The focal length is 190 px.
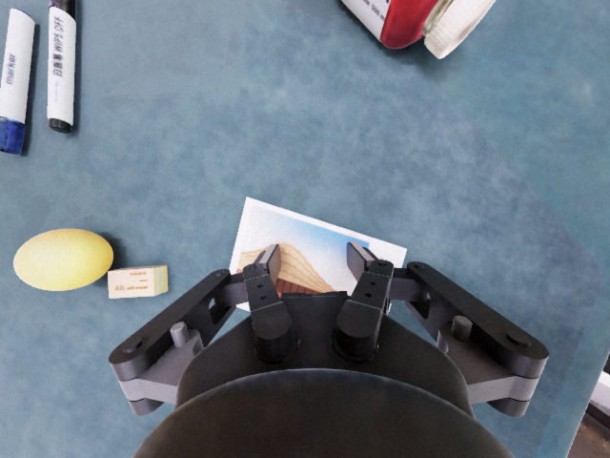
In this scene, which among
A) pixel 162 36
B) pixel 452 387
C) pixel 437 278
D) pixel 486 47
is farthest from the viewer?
pixel 162 36

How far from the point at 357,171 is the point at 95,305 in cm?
27.5

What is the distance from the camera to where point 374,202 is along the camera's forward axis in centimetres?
16.0

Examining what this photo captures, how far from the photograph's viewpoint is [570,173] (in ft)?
0.490

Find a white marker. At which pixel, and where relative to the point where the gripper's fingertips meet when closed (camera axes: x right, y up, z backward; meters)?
(12, 89), offset (-0.286, 0.154, -0.022)

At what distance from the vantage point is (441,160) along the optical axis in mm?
157

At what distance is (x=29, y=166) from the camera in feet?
0.612

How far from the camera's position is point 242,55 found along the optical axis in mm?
173

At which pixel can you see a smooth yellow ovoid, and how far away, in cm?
(57,271), 13.6 cm

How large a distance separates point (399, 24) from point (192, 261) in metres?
0.254

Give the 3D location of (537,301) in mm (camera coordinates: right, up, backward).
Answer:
(185, -57, -148)

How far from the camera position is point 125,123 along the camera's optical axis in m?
0.180

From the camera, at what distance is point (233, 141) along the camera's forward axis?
171 millimetres

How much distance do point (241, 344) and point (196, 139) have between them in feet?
0.604

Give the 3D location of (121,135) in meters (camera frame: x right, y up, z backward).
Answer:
(-0.178, 0.091, -0.180)

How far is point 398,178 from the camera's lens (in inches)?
6.26

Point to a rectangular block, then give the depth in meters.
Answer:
[126,284], 0.159 meters

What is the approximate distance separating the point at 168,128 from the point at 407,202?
230 millimetres

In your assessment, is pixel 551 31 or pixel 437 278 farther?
pixel 551 31

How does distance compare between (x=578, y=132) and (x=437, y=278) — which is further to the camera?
(x=578, y=132)
